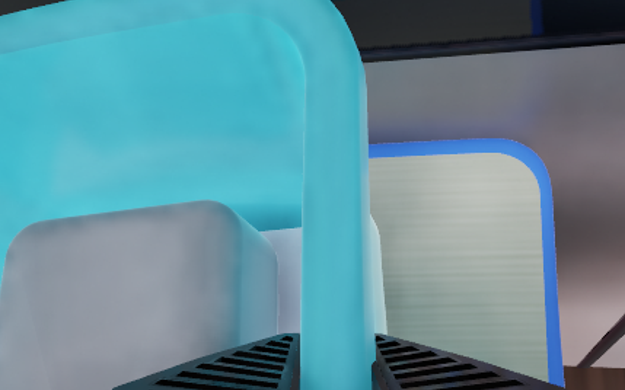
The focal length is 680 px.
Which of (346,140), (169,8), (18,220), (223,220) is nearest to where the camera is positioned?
(346,140)

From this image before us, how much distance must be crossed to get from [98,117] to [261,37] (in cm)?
5.8

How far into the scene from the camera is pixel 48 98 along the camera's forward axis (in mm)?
169

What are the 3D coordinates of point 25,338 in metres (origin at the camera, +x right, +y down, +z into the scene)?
(-0.071, 0.036, 0.170)

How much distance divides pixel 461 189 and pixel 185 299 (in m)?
0.12

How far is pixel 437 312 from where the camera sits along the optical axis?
0.772 feet

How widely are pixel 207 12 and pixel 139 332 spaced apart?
76 mm

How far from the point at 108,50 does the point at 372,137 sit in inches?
5.21

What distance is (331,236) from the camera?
110 mm

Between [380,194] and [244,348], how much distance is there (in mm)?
146

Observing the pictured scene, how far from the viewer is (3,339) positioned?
172 millimetres

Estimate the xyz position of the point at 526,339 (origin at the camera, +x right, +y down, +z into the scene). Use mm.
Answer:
(70, 48, 225)

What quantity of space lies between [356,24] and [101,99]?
2.89 inches

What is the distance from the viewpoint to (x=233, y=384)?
96 millimetres

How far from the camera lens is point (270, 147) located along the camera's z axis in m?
0.18

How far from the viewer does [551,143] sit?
25.8 cm

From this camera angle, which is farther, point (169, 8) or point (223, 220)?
point (223, 220)

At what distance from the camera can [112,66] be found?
6.15 inches

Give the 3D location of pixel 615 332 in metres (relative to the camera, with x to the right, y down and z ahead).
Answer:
(0.274, 0.124, 0.618)

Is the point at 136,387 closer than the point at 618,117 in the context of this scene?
Yes

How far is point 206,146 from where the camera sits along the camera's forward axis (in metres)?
0.19

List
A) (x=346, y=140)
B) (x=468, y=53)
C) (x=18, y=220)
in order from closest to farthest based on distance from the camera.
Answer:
(x=346, y=140) → (x=468, y=53) → (x=18, y=220)
